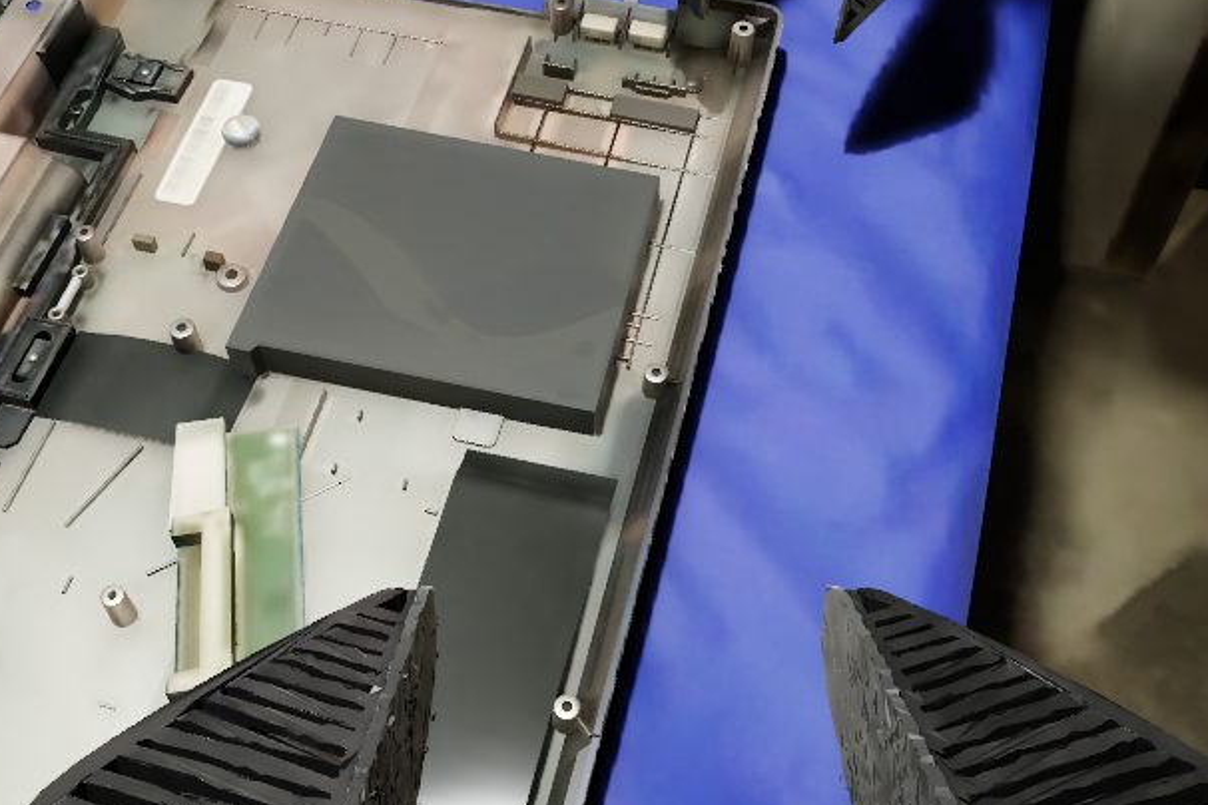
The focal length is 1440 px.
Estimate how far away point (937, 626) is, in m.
0.144
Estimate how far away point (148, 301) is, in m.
0.408
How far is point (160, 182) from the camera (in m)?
0.433
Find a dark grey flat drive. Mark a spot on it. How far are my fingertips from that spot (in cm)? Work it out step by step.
Where the fingertips would meet: at (629, 606), depth: about 16.1 cm
Dark grey flat drive: at (385, 264), depth: about 39.8 cm
Forward = object depth - fingertip depth = 39.8 - 16.1 = 23.7 cm
Right of the fingertips: about -5.9 cm
Down from the fingertips: about -6.1 cm
Straight-line distance = sqrt(forward^2 + right^2 + down^2) = sqrt(23.7^2 + (-5.9)^2 + (-6.1)^2) = 25.2 cm
